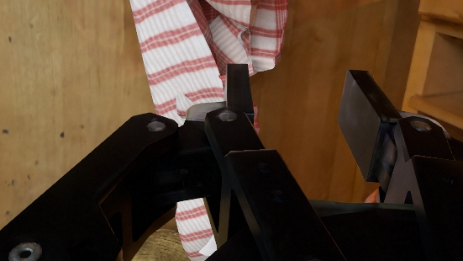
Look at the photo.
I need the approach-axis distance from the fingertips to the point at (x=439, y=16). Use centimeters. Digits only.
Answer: 20.0
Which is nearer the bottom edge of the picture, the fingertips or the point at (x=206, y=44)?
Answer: the fingertips
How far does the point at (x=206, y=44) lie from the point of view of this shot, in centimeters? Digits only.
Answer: 38.1
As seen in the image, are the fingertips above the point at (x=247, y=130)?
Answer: yes
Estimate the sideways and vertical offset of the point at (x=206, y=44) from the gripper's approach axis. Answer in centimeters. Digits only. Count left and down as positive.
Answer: 3.4, 5.8
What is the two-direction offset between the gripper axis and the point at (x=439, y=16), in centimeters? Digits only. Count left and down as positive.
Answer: -14.2, 3.2
